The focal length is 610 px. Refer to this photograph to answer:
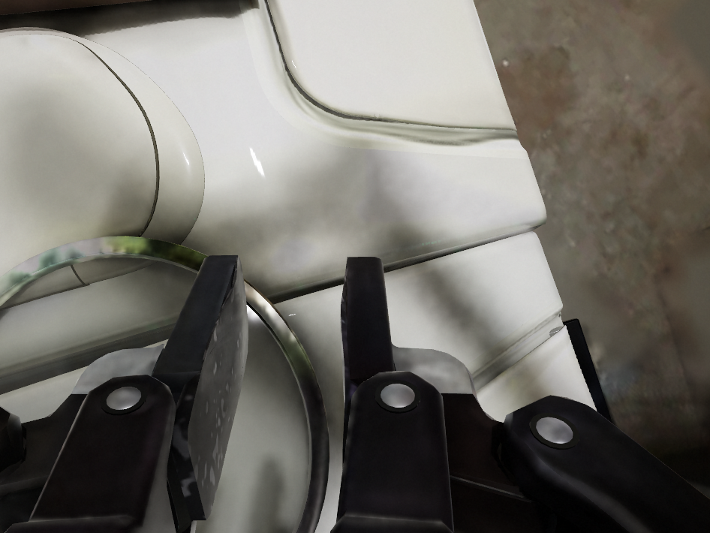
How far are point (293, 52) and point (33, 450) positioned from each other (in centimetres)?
26.6

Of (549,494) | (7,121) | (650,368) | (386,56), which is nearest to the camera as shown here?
(549,494)

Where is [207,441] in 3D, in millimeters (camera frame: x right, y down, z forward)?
(-22, 26, 90)

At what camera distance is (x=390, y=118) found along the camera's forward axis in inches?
13.07

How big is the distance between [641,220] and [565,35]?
390mm

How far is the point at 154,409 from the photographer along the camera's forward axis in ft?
0.25

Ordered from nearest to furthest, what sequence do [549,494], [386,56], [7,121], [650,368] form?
1. [549,494]
2. [7,121]
3. [386,56]
4. [650,368]

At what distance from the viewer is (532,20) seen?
3.959 feet

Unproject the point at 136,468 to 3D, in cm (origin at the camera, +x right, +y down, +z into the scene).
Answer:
(-2.4, 2.2, 6.8)

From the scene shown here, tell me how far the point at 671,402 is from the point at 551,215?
16.00 inches

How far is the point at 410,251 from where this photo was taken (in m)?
0.32

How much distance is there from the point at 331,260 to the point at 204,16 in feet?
0.44

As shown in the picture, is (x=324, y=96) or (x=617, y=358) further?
(x=617, y=358)

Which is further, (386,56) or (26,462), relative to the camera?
(386,56)

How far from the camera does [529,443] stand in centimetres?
7.1

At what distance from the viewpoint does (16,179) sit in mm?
283

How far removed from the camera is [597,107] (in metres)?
1.18

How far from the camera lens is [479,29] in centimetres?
37.6

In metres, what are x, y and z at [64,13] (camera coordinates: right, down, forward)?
(-0.146, -0.127, 0.306)

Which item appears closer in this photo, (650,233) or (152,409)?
(152,409)

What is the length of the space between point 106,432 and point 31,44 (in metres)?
0.28

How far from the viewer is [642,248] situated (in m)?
1.16

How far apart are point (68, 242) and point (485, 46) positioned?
10.34 inches
